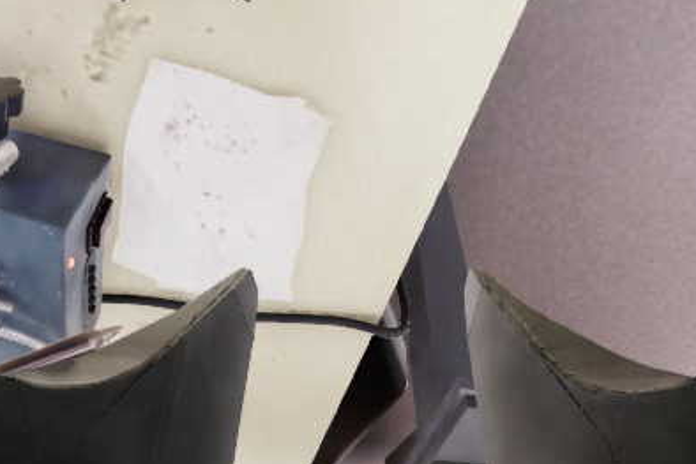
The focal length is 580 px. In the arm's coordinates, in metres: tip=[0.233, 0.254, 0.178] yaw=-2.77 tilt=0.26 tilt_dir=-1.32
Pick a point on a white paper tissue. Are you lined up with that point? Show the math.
White paper tissue: pixel (179, 217)
Where the gripper would land: (359, 74)
Error right in the picture: about -0.094 m
Error up in the picture: about -0.071 m
Picture right, in the arm's axes = (cos(yaw), sin(yaw)) = (cos(-2.77), sin(-2.77)) = (-0.932, -0.363)
Picture up, in the arm's axes = (-sin(yaw), cos(yaw)) = (0.363, -0.932)
Move = error right * picture right + error up * picture up = -0.094 * (-0.932, -0.363) + (-0.071) * (0.363, -0.932) = (0.062, 0.100) m
Target = tip + move = (0.233, 0.254) + (0.062, 0.100) = (0.295, 0.354) m
Distance to move = sqrt(0.062^2 + 0.100^2) = 0.118 m
Lined up (within 0.02 m)? 0.118 >= 0.02, so no
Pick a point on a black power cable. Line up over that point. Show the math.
Black power cable: pixel (391, 332)
Where the gripper would land: (359, 74)
Error right in the picture: about 0.014 m
Error up in the picture: about -0.149 m
Picture right, in the arm's axes = (cos(yaw), sin(yaw)) = (cos(-2.77), sin(-2.77)) = (-0.932, -0.363)
Picture up, in the arm's axes = (-sin(yaw), cos(yaw)) = (0.363, -0.932)
Move = error right * picture right + error up * picture up = 0.014 * (-0.932, -0.363) + (-0.149) * (0.363, -0.932) = (-0.067, 0.134) m
Target = tip + move = (0.233, 0.254) + (-0.067, 0.134) = (0.166, 0.388) m
Distance to move = sqrt((-0.067)^2 + 0.134^2) = 0.150 m
Lined up before moving (within 0.02 m)? 0.150 >= 0.02, so no
